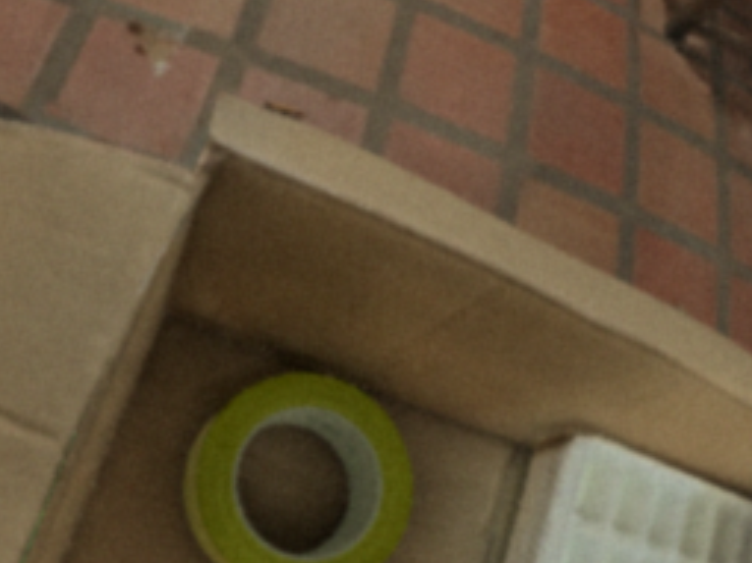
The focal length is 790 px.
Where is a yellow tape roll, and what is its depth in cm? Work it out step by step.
Pixel: (219, 449)
Opposite edges: (183, 484), (412, 484)
Apparent span = 412 − 183 = 229 px
Actual span ≈ 11.6 cm
Distance = focal length × actual span / apparent span = 790 × 11.6 / 229 = 40.0 cm
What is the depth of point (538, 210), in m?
1.42
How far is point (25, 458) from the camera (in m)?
0.23
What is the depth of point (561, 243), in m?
1.41
